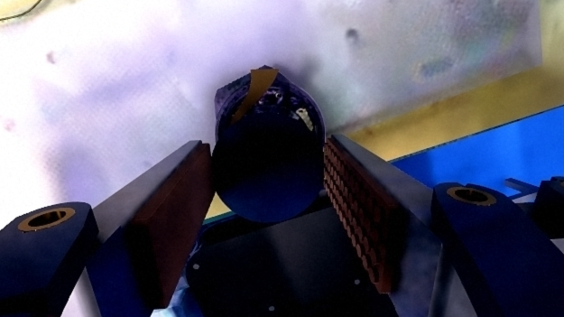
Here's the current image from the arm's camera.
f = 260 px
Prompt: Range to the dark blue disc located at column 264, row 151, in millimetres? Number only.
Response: 97

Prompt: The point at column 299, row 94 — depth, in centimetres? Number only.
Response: 10.8

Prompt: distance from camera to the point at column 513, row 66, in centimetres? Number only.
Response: 12.0

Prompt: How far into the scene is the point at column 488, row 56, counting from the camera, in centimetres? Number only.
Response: 11.8

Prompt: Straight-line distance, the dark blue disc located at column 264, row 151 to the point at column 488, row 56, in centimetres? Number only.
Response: 11.0

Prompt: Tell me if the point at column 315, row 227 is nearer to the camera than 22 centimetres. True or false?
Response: False.

